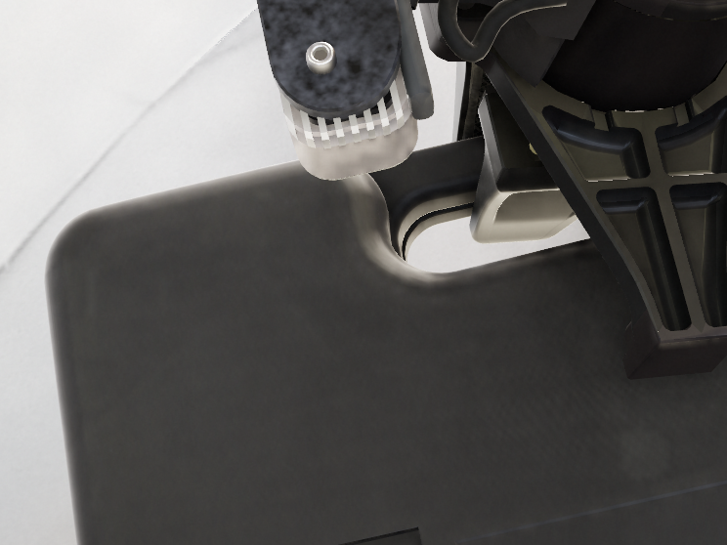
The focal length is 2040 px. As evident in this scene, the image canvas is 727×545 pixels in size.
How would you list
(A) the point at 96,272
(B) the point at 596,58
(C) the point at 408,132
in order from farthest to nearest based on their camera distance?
(A) the point at 96,272 → (B) the point at 596,58 → (C) the point at 408,132

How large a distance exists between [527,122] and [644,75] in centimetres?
2.7

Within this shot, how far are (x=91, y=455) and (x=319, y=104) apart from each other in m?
0.133

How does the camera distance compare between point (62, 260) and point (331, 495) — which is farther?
point (62, 260)

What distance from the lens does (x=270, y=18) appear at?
0.385m

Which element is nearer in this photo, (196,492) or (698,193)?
(698,193)

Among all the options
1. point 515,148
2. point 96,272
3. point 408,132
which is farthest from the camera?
point 96,272

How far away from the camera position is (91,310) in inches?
19.15

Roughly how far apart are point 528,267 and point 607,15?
3.29 inches

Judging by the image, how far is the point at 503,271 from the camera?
0.474 meters

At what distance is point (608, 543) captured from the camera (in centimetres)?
44.3

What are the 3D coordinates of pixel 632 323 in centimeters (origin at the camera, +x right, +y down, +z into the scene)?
(5.6, 1.1, 42.1)

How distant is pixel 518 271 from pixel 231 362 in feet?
0.230

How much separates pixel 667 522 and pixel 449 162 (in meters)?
0.112

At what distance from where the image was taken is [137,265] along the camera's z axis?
489 millimetres

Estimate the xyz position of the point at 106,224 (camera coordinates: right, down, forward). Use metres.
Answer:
(-0.062, -0.012, 0.495)

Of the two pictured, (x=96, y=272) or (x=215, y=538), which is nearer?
(x=215, y=538)

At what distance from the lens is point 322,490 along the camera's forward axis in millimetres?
459

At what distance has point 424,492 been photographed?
455 mm

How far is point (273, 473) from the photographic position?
1.517 feet

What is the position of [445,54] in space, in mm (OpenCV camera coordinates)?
(17, -47, 434)

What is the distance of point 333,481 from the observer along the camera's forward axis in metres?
0.459

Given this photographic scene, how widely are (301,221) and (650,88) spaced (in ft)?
0.326
